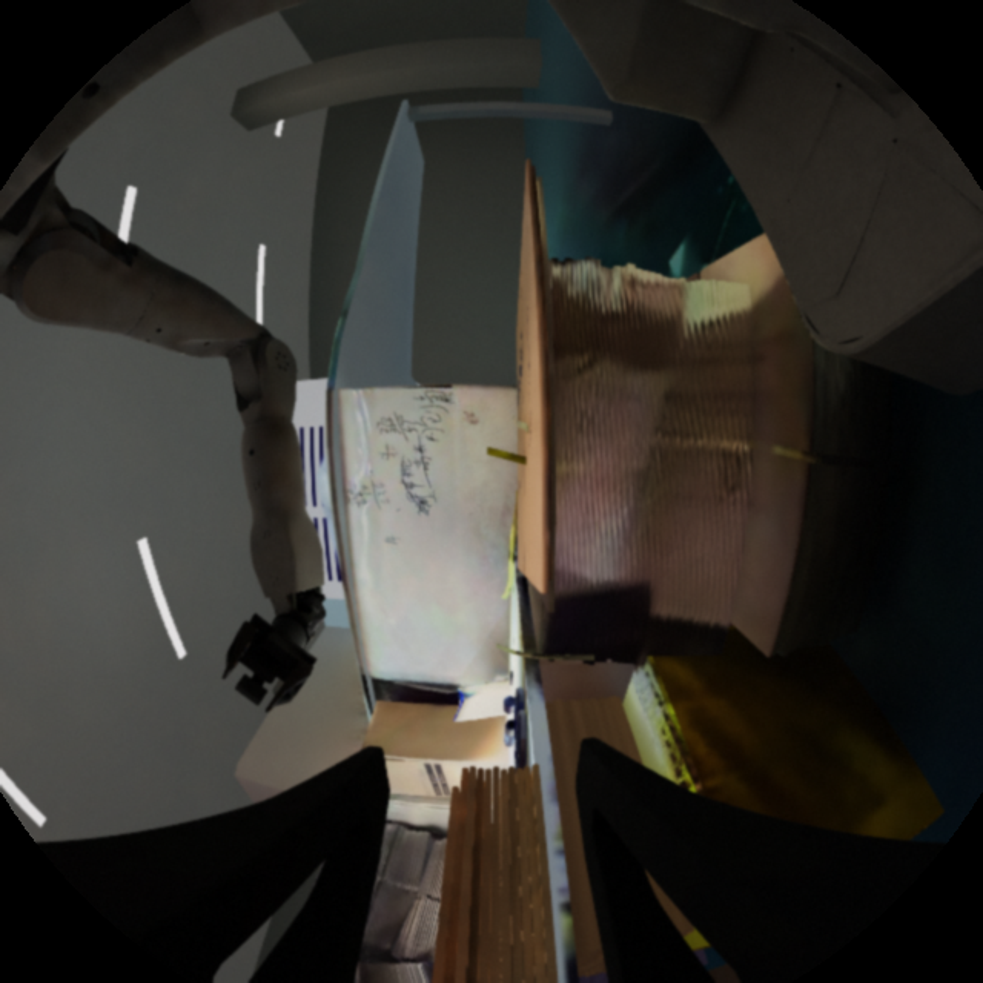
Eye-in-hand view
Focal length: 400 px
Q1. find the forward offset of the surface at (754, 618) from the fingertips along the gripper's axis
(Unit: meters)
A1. 0.280 meters

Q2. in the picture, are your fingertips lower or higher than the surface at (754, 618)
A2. Lower

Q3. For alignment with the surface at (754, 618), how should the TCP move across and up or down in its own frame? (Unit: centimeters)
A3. 28.9 centimeters right, then 9.7 centimeters down

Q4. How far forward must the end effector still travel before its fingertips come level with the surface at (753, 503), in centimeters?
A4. 30.3 centimeters

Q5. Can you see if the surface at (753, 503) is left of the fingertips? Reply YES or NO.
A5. NO

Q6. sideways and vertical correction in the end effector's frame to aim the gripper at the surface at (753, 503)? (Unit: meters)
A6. 0.287 meters right, then 0.027 meters up

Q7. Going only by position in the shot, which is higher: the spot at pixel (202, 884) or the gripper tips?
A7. The gripper tips

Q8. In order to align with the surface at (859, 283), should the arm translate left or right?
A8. Right

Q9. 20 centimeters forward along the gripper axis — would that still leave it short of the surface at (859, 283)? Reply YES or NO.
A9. NO

